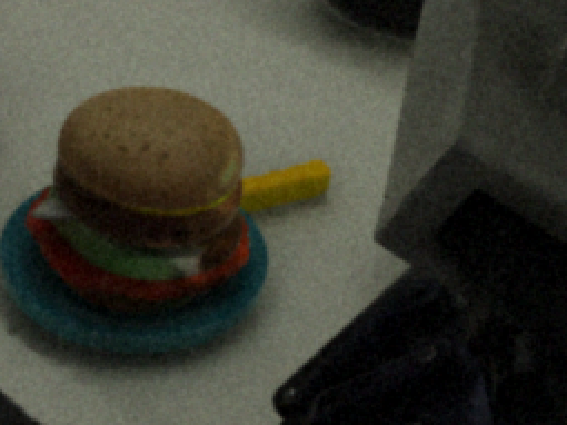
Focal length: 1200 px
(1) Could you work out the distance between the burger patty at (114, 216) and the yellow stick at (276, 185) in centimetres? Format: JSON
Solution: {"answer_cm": 10.4}
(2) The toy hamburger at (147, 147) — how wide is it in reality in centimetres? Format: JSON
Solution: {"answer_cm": 6.3}
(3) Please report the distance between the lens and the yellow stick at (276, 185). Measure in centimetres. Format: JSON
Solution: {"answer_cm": 48.7}
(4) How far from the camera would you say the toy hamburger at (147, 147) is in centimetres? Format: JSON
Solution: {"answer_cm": 39.6}
